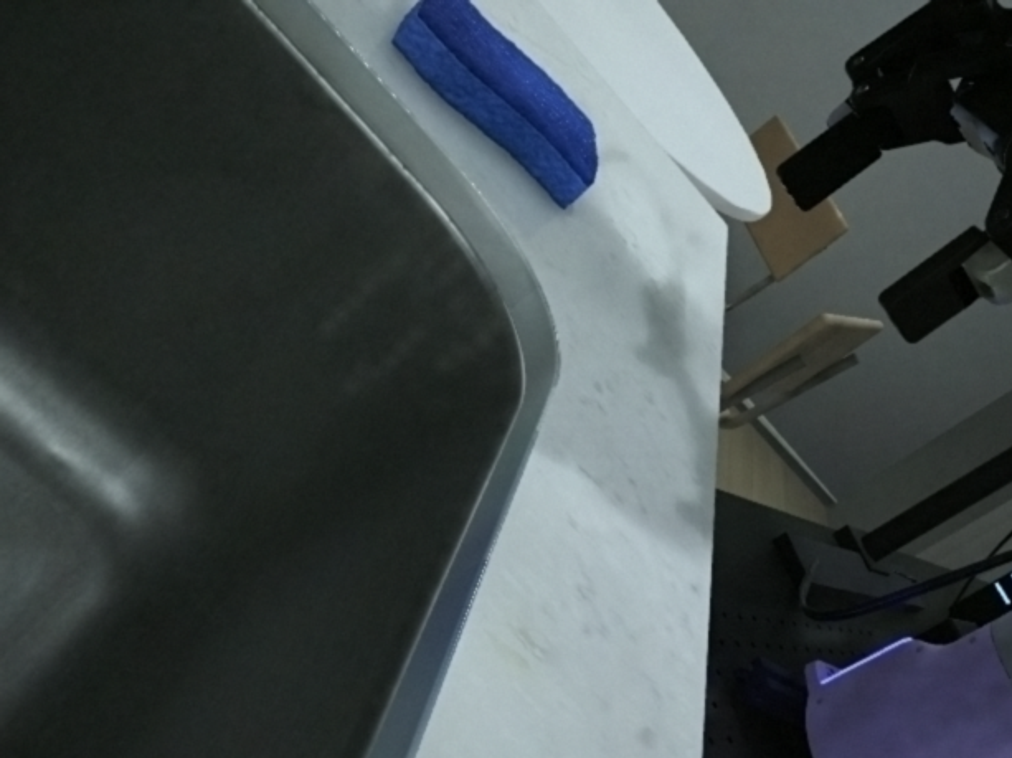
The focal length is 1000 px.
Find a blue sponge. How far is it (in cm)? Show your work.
Pixel: (515, 116)
Edges: (412, 8), (594, 181)
Size in pixels = sqrt((594 - 412)**2 + (181 - 8)**2) = 251 px
Actual size ~ 11.2 cm
Depth = focal length * actual size / size in pixels = 1000 * 11.2 / 251 = 44.6 cm
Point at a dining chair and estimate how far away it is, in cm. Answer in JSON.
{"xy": [783, 372], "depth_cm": 159.2}
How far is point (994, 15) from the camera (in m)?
0.368
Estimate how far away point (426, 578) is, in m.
0.289
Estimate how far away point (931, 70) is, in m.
0.350
